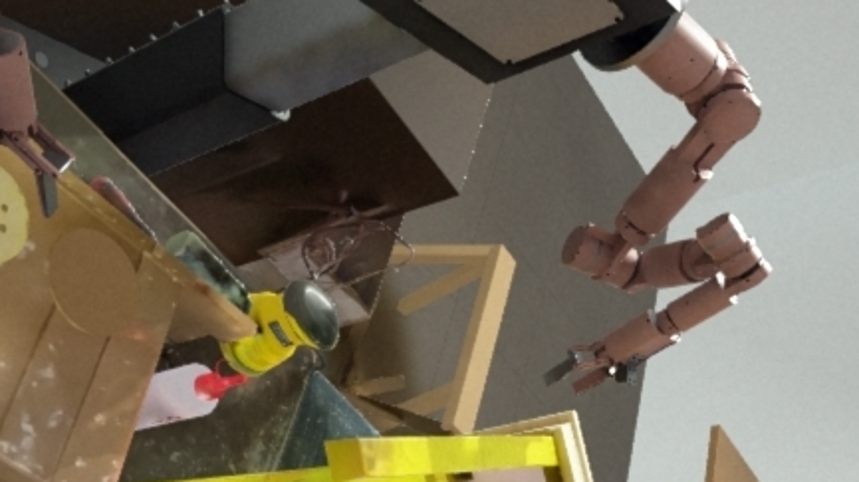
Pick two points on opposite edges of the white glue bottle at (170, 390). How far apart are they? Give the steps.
Physical span ≈ 5.8 cm
Edges: (167, 371), (177, 420)
Span in pixels = √((177 − 167)² + (420 − 371)²) = 50 px
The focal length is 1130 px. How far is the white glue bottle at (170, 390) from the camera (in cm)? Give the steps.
Depth = focal length × physical span / span in pixels = 1130 × 5.8 / 50 = 131.1 cm
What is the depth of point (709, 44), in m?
1.537
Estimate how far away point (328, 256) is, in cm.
262.0
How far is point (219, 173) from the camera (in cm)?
246.0
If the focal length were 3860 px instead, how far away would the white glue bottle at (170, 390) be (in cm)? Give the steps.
Depth = focal length × physical span / span in pixels = 3860 × 5.8 / 50 = 447.8 cm
